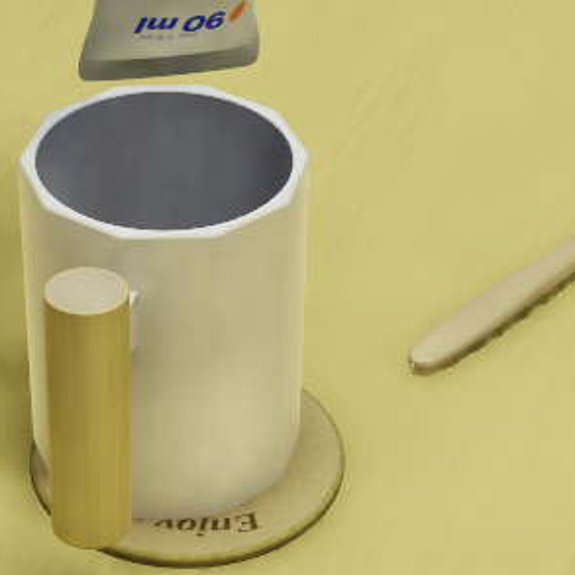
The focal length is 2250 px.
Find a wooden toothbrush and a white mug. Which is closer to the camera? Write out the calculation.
Wooden toothbrush: pixel (460, 332), depth ≈ 76.1 cm
White mug: pixel (126, 324), depth ≈ 60.0 cm
Compare the depths: 60.0 < 76.1
Answer: white mug
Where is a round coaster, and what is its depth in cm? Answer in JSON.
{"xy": [163, 542], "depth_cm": 67.9}
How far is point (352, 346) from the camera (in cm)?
76.7
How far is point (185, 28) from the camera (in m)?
0.617
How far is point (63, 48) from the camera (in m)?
0.916
